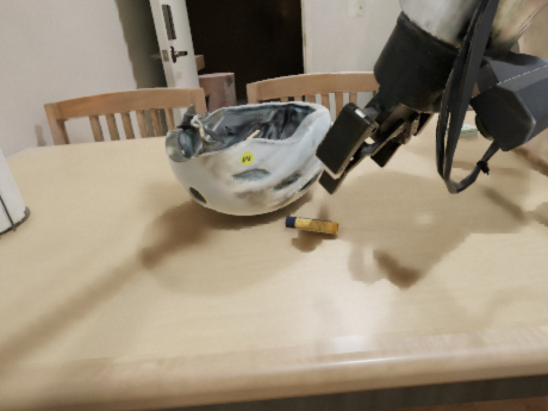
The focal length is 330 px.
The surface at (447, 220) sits 0.424 metres from the camera.
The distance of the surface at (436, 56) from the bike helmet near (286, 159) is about 0.198 metres.
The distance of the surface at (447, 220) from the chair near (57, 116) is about 1.084 metres.
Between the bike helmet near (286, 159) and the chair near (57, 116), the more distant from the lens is the chair.
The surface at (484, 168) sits 0.328 metres from the camera.
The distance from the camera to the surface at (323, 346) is 0.275 metres.
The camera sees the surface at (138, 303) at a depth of 0.338 metres.
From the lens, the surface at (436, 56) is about 0.228 metres away.
